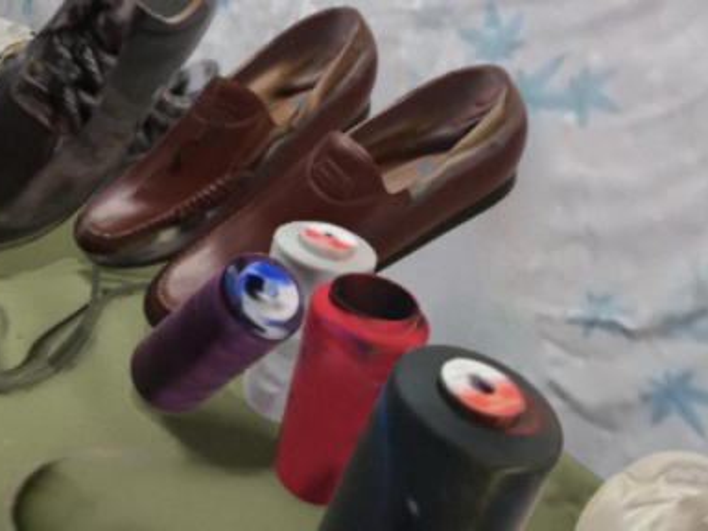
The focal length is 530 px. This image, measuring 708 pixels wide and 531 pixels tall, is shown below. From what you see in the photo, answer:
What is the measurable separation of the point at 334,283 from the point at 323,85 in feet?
0.70

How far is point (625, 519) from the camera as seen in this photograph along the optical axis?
226 mm

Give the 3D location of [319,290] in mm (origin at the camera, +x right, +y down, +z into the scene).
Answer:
(-15, 11, 230)

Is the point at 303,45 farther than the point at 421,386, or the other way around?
the point at 303,45

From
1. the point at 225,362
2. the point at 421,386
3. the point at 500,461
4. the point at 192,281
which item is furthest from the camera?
the point at 192,281

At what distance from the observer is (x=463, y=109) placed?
0.40 meters

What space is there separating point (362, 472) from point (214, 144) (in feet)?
0.88

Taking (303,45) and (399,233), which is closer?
(399,233)

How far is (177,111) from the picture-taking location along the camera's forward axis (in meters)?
0.47

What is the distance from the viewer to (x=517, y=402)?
178 millimetres

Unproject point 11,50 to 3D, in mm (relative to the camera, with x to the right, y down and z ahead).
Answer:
(-465, -292, 700)

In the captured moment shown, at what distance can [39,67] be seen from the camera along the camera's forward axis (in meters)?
0.32

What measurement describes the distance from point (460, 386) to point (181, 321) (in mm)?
127

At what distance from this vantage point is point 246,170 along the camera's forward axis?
37.3 centimetres

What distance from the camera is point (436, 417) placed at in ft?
0.55

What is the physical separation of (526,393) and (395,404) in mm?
53

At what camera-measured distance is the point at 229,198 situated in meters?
0.37

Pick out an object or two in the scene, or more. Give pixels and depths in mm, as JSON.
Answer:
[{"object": "purple thread cone", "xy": [264, 308], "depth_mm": 216}, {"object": "dark work boot", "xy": [47, 96], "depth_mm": 324}]
